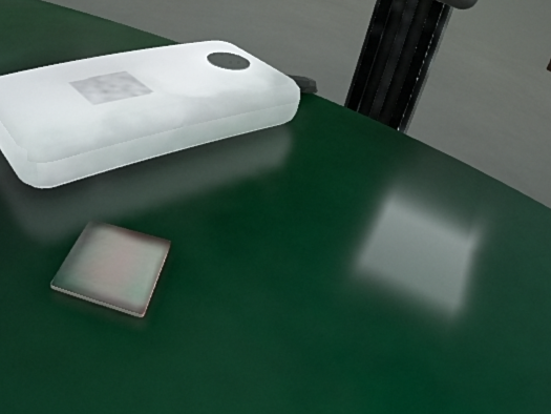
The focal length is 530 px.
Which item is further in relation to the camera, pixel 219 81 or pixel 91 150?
pixel 219 81

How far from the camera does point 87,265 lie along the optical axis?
0.536 ft

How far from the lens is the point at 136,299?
157 millimetres

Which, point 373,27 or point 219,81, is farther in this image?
point 373,27

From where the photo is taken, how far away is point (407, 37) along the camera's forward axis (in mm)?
711

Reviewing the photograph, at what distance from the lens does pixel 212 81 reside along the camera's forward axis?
0.245 m

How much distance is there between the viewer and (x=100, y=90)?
21.6cm

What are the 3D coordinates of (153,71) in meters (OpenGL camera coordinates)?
(-0.057, 0.065, -0.241)

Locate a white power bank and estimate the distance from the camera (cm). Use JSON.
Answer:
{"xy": [132, 105], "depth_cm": 21.0}

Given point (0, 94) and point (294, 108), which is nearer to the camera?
point (0, 94)

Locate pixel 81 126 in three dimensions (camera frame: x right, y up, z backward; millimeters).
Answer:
(-74, 32, -190)

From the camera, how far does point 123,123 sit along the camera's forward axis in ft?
0.657

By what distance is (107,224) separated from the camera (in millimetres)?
181

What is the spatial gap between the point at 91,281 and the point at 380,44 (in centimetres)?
66.6

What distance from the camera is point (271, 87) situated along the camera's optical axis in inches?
10.01

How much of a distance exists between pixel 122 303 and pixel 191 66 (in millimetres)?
141

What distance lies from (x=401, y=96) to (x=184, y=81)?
0.562 meters

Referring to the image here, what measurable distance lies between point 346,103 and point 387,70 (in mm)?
93
